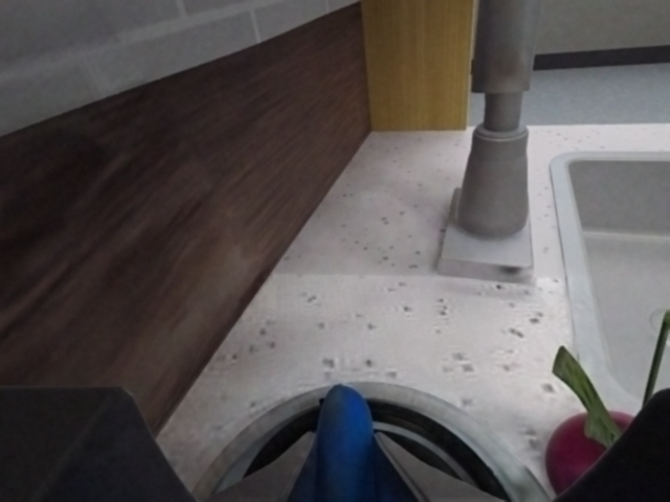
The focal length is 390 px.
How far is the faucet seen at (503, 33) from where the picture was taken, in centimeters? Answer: Roughly 11.9cm.
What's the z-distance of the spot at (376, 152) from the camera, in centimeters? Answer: About 40.3cm from the camera.
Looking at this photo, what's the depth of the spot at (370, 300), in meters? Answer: I'd say 0.229m.
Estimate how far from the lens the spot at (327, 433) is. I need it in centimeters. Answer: Maybe 12.2cm.
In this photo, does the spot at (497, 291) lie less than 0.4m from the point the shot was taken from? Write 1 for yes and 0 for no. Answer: 1
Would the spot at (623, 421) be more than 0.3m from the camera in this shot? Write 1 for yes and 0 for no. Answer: 0
